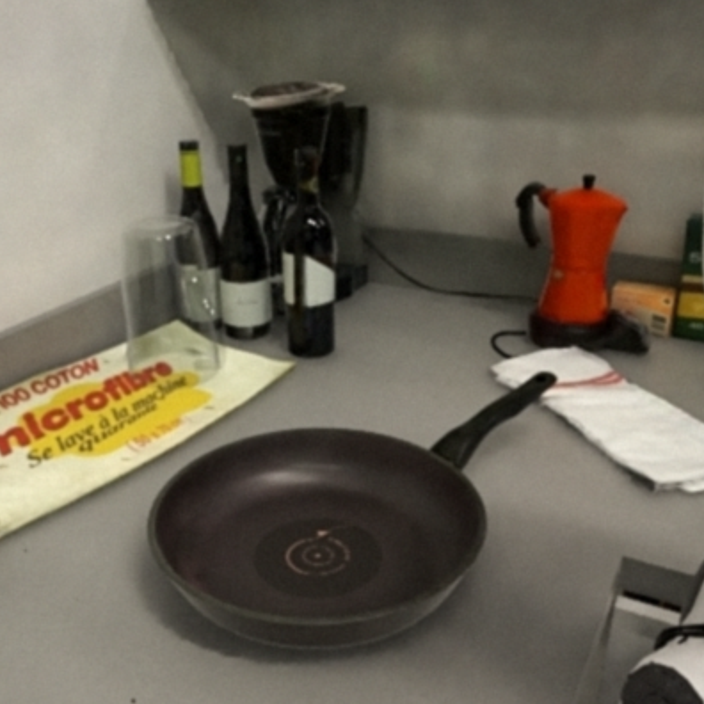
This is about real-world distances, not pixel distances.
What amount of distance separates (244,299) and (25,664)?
70.5 cm

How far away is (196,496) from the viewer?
2.718 feet

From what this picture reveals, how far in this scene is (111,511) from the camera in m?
0.856

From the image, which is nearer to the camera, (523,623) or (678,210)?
(523,623)

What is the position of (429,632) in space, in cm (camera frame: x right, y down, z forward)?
(6.6, 24.0, 69.1)

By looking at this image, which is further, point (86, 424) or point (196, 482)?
point (86, 424)

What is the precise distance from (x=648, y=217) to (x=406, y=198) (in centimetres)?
40.7

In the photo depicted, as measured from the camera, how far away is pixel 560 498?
0.880 meters

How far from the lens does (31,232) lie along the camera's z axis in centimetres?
108.9

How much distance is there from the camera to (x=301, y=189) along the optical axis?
3.757ft

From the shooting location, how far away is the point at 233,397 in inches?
42.94

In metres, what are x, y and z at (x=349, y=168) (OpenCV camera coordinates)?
(-0.006, -0.316, 1.429)

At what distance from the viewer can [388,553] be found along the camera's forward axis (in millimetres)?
784

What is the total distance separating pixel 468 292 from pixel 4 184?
2.493 feet

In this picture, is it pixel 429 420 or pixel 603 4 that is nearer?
pixel 429 420

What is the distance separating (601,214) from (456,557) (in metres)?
0.596

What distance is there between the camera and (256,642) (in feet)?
2.222

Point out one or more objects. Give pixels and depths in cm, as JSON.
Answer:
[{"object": "yellow printed cloth", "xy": [84, 434], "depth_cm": 99.7}, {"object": "dark frying pan", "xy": [360, 534], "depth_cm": 81.2}, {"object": "white towel", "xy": [637, 436], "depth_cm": 98.5}, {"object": "red moka pot", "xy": [576, 217], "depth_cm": 115.9}]
